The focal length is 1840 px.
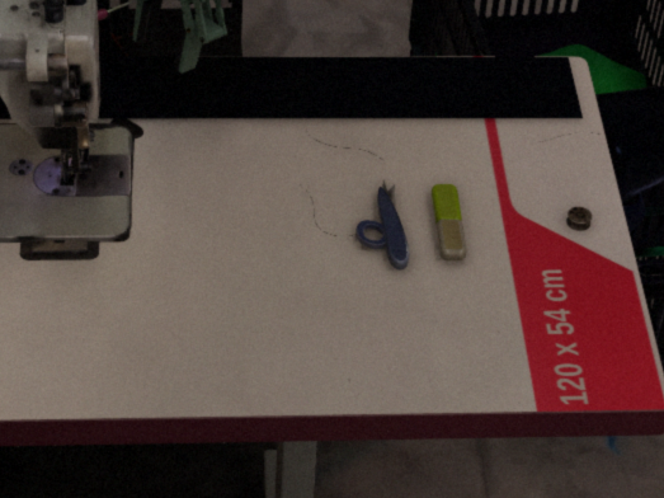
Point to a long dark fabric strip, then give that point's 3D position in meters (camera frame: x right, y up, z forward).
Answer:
(434, 87), at (0.116, 0.183, 2.072)

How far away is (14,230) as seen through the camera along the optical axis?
1.877 meters

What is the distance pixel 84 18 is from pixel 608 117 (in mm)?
838

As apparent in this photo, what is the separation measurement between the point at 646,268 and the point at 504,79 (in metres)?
0.627

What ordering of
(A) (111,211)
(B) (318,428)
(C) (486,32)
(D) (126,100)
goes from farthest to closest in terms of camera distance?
(C) (486,32) > (D) (126,100) > (A) (111,211) > (B) (318,428)

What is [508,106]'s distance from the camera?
205.4 centimetres

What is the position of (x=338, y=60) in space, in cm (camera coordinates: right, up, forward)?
(0.7, 21.5, 209.8)

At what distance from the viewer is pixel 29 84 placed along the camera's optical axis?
1.798 meters

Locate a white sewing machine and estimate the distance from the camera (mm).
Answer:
(60, 76), 1793 mm

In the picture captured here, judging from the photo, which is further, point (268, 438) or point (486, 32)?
point (486, 32)

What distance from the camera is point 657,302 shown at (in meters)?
2.683

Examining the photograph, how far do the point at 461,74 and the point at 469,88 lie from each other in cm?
2.6

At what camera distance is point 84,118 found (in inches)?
70.02

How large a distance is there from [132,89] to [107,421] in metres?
0.475

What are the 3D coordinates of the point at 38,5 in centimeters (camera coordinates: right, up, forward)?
(-28.5, 23.6, 178.6)

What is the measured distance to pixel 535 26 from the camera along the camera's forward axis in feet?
9.739

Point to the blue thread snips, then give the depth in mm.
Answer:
(390, 240), 1876 mm

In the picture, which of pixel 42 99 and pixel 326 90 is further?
pixel 326 90

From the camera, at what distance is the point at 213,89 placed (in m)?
2.050

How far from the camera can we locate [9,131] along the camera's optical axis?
1986 millimetres
